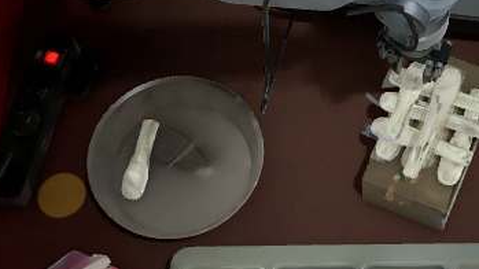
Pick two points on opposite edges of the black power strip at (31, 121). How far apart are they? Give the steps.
Physical span ≈ 6.7 cm
Endpoints: (9, 113), (53, 130)
Apparent span = sqrt((53 - 9)^2 + (130 - 113)^2) = 47 px
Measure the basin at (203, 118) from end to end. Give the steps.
Physical span ≈ 25.5 cm
Endpoints: (86, 157), (263, 157)
Apparent span = 263 - 86 = 177 px
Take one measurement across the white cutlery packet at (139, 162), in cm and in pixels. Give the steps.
Physical span ≈ 12.7 cm
Endpoints: (128, 198), (154, 120)
Apparent span = sqrt((154 - 128)^2 + (198 - 120)^2) = 82 px
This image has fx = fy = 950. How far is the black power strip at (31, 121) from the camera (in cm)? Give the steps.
Distance = focal length * physical span / apparent span = 950 * 6.7 / 47 = 135.4 cm
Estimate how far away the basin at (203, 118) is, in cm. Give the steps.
Distance = focal length * physical span / apparent span = 950 * 25.5 / 177 = 136.9 cm
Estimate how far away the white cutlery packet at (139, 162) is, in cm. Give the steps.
Distance = focal length * physical span / apparent span = 950 * 12.7 / 82 = 147.1 cm
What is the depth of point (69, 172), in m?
1.425
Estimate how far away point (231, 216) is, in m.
1.333
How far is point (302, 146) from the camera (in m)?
1.443
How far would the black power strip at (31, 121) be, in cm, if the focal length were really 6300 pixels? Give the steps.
Distance = focal length * physical span / apparent span = 6300 * 6.7 / 47 = 898.1 cm
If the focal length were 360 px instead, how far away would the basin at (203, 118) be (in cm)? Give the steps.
Distance = focal length * physical span / apparent span = 360 * 25.5 / 177 = 51.9 cm
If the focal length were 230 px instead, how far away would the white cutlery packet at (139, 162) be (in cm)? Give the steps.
Distance = focal length * physical span / apparent span = 230 * 12.7 / 82 = 35.6 cm
